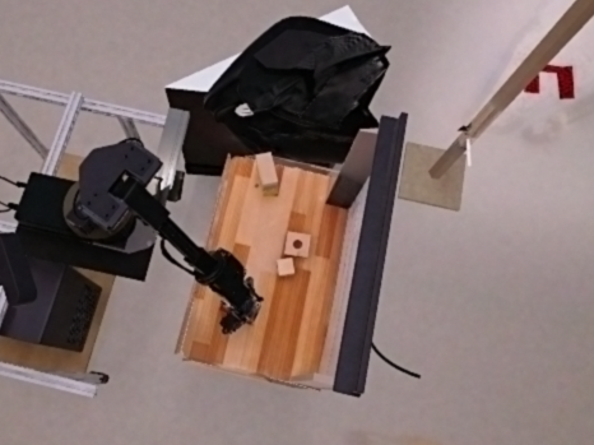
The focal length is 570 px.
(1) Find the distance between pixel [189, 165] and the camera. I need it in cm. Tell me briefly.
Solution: The range from the camera to pixel [189, 165] is 160.7 centimetres.
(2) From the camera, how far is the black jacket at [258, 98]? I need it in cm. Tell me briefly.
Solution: The distance between the lens and the black jacket at [258, 98] is 115.6 centimetres.
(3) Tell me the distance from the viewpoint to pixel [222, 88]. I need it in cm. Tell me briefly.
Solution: Looking through the camera, pixel [222, 88] is about 115.3 centimetres away.
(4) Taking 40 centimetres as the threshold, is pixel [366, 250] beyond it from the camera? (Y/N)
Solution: Y
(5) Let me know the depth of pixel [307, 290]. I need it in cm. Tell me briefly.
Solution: Pixel [307, 290] has a depth from the camera of 106.3 centimetres.
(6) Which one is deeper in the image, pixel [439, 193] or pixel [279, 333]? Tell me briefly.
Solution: As for pixel [279, 333] and pixel [439, 193], the farther away is pixel [439, 193].
